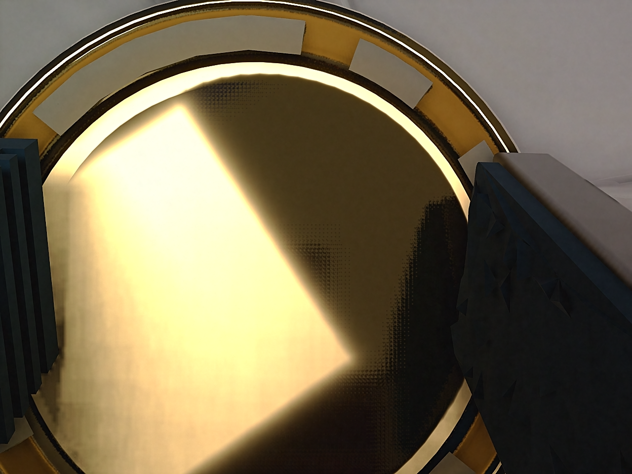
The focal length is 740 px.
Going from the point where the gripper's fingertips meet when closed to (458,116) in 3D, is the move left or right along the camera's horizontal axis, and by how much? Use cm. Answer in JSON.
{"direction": "right", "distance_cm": 2.2}

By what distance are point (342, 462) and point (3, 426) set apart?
3.7 centimetres

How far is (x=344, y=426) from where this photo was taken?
8.4 cm

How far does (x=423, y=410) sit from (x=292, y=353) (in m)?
0.016

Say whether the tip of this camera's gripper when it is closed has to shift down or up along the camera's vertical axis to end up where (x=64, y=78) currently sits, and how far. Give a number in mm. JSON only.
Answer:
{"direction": "up", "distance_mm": 19}

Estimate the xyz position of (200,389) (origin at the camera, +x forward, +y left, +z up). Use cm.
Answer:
(8.4, 1.3, -1.7)

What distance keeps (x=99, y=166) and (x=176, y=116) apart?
1.1 centimetres

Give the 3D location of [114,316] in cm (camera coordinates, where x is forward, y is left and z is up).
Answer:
(8.4, 2.3, -0.9)

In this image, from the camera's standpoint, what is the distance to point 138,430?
0.272ft

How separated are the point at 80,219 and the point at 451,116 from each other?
0.144 feet

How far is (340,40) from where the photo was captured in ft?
0.272

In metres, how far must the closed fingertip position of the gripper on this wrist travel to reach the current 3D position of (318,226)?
0.011

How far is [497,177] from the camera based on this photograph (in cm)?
6.9

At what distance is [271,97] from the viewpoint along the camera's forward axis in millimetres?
88

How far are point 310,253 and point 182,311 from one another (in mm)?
16

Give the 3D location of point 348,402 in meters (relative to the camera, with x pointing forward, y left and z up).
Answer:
(0.084, -0.004, -0.019)

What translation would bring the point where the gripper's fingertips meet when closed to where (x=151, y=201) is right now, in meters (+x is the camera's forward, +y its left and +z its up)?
(0.008, 0.012, 0.006)

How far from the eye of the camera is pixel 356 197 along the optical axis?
0.285 ft

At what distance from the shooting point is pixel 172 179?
0.282 ft

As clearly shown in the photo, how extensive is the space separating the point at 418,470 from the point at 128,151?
49 millimetres

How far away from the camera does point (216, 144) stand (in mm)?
87

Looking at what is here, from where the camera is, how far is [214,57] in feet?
0.287
